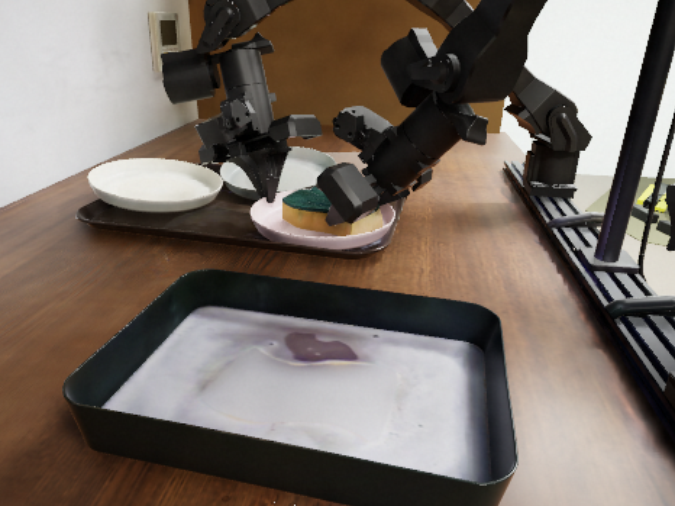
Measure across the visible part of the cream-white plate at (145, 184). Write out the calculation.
Real size ≈ 18.2 cm
Edges: (90, 185), (221, 185)
Size in pixels = 221 - 90 = 131 px
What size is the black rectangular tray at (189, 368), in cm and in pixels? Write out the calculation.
Real size ≈ 27.6 cm
Edges: (110, 339), (515, 427)
Size in pixels = sqrt((515 - 110)^2 + (427 - 339)^2) = 414 px
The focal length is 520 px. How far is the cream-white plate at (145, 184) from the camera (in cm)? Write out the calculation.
Distance = focal length * real size / size in pixels = 520 * 18.2 / 131 = 72.2 cm
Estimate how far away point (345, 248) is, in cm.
60.5
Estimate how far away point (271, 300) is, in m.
0.460
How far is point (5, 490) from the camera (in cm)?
29.8
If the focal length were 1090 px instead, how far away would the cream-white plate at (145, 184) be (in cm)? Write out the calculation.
Distance = focal length * real size / size in pixels = 1090 * 18.2 / 131 = 151.4 cm
